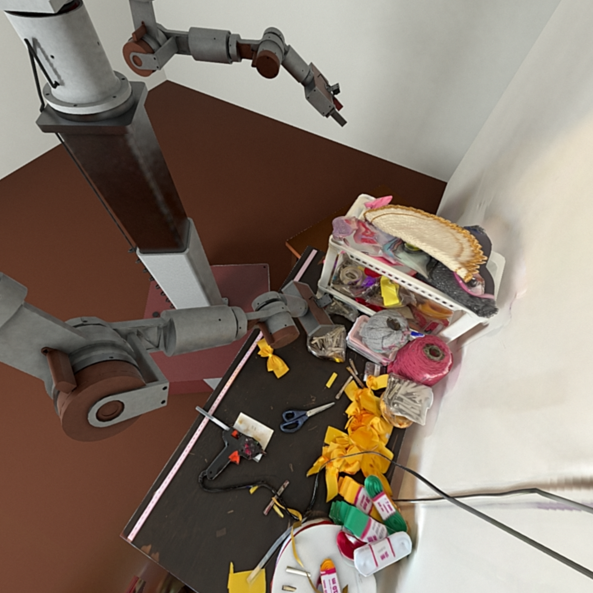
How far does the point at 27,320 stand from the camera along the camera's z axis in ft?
0.891

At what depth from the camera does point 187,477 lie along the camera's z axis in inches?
26.21

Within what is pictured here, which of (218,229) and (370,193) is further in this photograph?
(218,229)

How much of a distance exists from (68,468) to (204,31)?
1737 millimetres

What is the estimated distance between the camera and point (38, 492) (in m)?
1.248

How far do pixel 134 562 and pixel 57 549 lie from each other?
30.9cm

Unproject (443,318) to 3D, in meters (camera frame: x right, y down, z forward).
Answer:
(0.405, 0.057, 0.764)

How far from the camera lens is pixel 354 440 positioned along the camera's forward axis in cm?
67.9

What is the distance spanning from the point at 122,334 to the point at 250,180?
2089mm

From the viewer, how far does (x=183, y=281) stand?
92.7 cm

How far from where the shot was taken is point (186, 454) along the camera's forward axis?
68.7 centimetres

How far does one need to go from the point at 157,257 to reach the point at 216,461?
552mm

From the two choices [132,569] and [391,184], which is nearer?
[132,569]

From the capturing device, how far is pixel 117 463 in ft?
4.288

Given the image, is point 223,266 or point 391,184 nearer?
point 223,266

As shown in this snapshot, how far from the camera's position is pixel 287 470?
68.1cm

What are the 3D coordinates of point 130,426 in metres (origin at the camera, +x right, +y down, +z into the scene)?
(-0.783, 0.613, 1.379)
